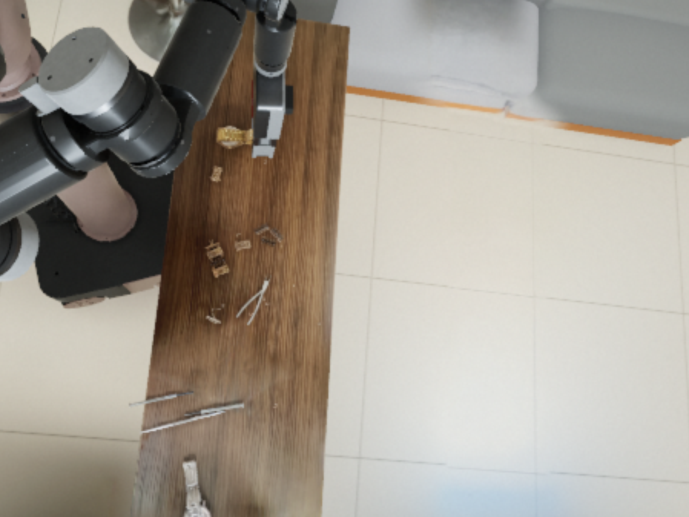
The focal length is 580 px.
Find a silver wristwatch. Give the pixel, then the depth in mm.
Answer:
[201,514], 929 mm

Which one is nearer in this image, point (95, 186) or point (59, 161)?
point (59, 161)

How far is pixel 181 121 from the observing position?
57.5cm

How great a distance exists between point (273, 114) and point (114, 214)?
3.470 feet

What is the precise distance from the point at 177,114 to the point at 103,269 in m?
1.395

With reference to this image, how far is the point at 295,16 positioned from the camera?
0.707 m

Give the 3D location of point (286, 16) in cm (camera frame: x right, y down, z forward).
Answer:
(-7.5, -30.0, 70.8)

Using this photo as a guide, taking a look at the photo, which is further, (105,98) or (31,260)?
(31,260)

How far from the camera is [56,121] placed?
50.5 cm

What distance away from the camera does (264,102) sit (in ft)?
2.628

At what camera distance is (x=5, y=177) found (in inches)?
20.26

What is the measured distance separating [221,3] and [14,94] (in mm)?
541

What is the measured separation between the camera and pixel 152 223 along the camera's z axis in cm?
188.3

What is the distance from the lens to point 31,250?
2.239 feet

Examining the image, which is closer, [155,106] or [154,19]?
[155,106]

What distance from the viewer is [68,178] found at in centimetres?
53.4

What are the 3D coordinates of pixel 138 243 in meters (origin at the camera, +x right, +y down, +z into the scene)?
(-0.683, -0.050, 1.861)

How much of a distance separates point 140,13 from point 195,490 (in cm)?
198.1
